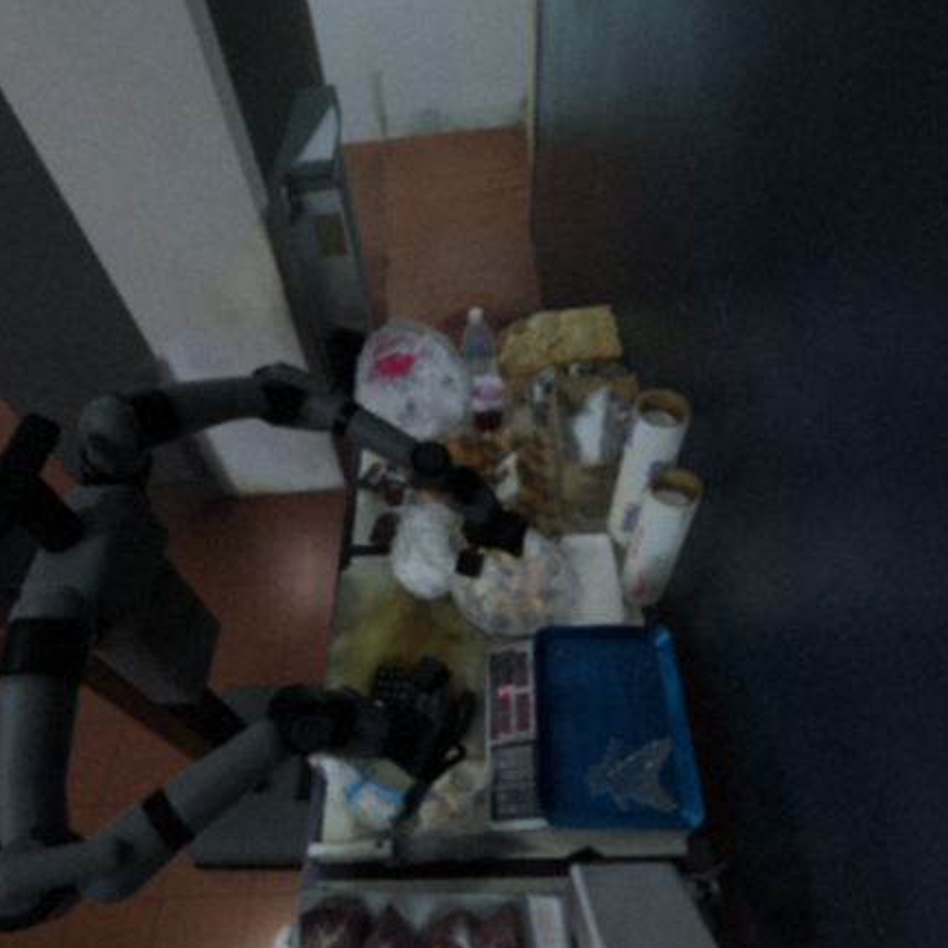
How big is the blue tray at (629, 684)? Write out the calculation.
Actual size: about 32.2 cm
Edges: (614, 626), (621, 829)
Size in the image = sqrt((621 - 614)^2 + (829 - 626)^2) = 203 px
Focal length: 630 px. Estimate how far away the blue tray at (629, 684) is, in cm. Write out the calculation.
Distance from the camera = focal length * actual size / size in the image = 630 * 32.2 / 203 = 99.9 cm
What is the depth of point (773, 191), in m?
0.717
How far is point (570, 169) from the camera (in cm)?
206.0
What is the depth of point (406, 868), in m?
1.004
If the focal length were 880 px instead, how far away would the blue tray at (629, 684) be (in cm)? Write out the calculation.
Distance from the camera = focal length * actual size / size in the image = 880 * 32.2 / 203 = 139.6 cm
